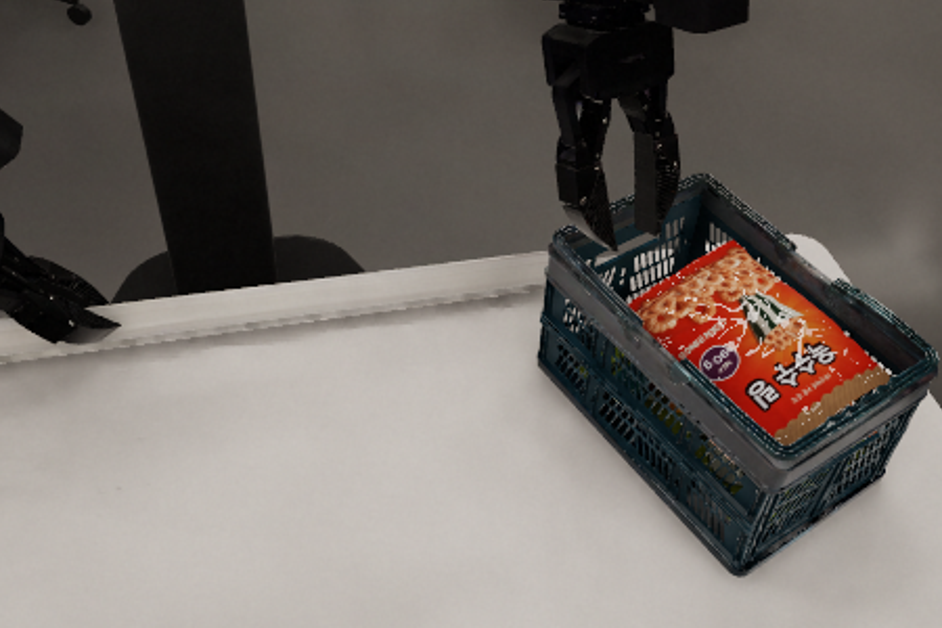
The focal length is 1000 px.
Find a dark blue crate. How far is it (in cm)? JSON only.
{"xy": [704, 402], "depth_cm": 79.2}
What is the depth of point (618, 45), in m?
0.707
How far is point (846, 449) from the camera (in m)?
0.809
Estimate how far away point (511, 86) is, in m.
2.776
